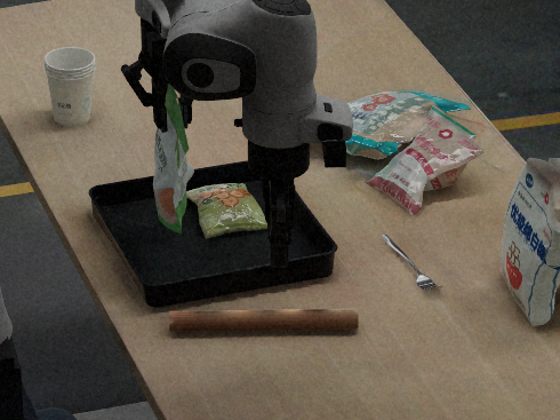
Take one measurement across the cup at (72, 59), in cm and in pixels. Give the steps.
Actual size ≈ 7.4 cm
Edge pixels: (44, 59), (94, 59)
Size in the image = 94 - 44 = 50 px
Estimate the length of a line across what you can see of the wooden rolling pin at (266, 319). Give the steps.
Actual size ≈ 24.6 cm
Edge pixels: (169, 321), (358, 318)
Size in the image = √((358 - 169)² + (321 - 318)²) = 189 px
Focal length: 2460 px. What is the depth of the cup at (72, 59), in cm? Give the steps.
Distance = focal length × actual size / size in the image = 2460 × 7.4 / 50 = 364.1 cm
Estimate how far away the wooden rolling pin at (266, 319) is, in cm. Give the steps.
Distance = focal length × actual size / size in the image = 2460 × 24.6 / 189 = 320.2 cm
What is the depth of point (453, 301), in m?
3.28
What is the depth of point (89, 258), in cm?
335.2
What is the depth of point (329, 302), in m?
3.27
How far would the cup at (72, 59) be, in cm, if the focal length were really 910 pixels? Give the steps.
Distance = focal length × actual size / size in the image = 910 × 7.4 / 50 = 134.7 cm
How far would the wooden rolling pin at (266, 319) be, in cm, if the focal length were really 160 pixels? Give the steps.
Distance = focal length × actual size / size in the image = 160 × 24.6 / 189 = 20.8 cm
